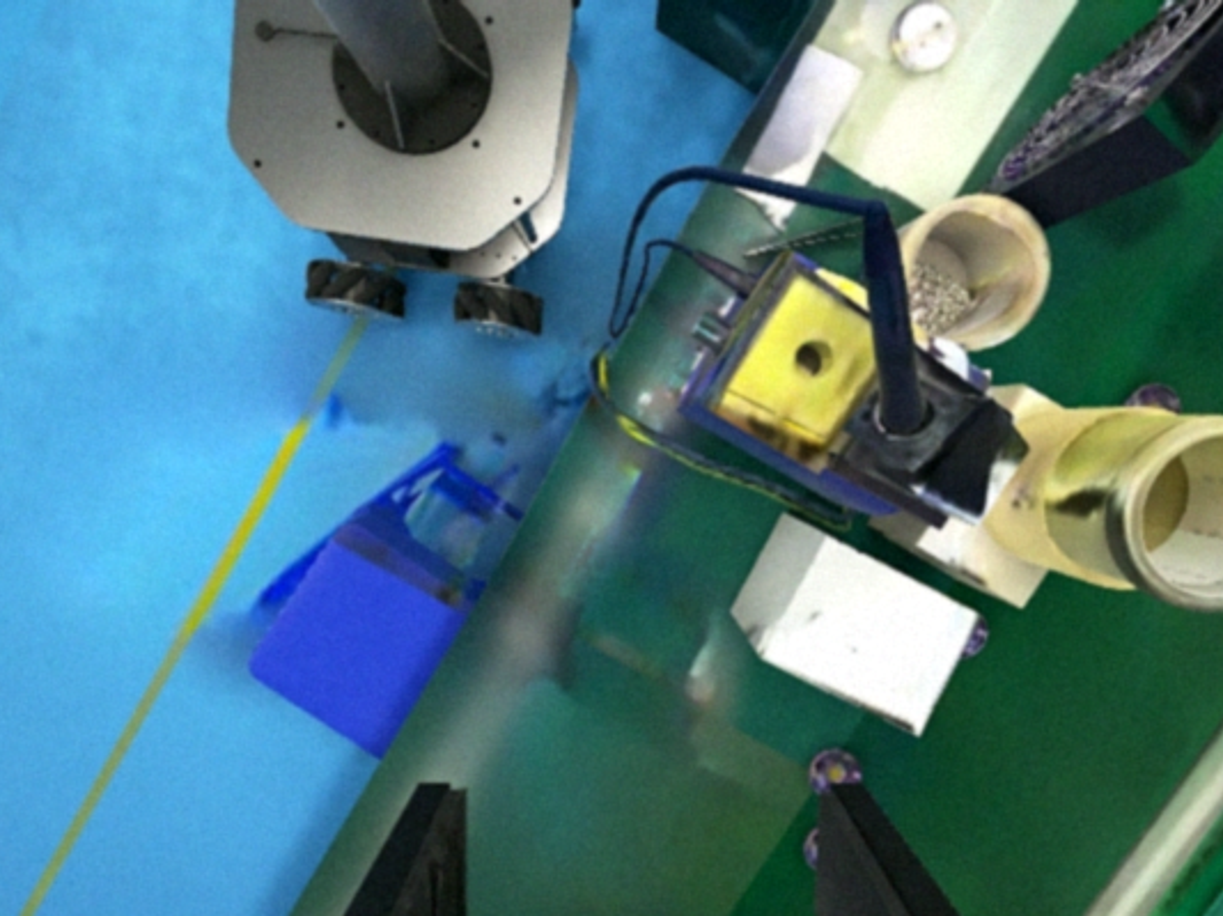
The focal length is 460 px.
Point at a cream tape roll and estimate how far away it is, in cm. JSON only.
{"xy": [1123, 533], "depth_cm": 22.1}
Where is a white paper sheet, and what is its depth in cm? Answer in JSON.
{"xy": [806, 92], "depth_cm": 34.8}
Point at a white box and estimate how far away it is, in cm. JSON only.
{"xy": [905, 639], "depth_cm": 30.8}
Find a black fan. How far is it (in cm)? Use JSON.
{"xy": [1194, 63], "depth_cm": 23.2}
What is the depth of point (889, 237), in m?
0.133
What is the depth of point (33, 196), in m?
1.056
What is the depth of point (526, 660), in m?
0.389
